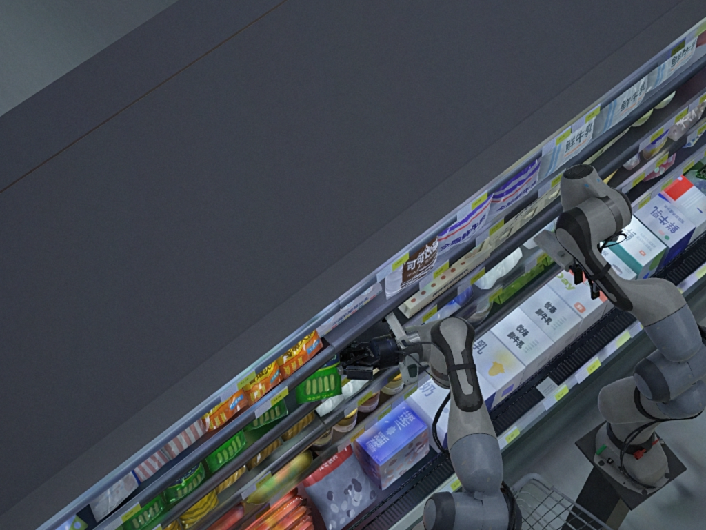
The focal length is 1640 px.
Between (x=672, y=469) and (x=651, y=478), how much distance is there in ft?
0.292

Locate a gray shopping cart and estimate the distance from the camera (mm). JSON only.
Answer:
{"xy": [545, 481], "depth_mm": 4290}

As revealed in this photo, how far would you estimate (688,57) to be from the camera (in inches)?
158.99

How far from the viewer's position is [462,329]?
12.105ft

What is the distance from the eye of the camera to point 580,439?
434.6 centimetres

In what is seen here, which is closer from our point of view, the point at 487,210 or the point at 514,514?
the point at 514,514

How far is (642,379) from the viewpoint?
3703mm

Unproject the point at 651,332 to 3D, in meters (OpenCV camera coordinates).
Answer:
(0.660, 0.149, 3.642)

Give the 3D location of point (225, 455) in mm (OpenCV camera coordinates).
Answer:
(-289, 429, 3714)

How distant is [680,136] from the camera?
14.762 feet

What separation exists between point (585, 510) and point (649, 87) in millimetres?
1093

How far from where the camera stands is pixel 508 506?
3.537 meters

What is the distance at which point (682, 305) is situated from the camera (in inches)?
142.84

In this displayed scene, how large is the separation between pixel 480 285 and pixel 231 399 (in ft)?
3.132

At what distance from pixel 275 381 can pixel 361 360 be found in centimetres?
25.7

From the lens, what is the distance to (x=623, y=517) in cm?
470.8

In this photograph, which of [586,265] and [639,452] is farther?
[639,452]

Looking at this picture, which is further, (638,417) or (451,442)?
(638,417)
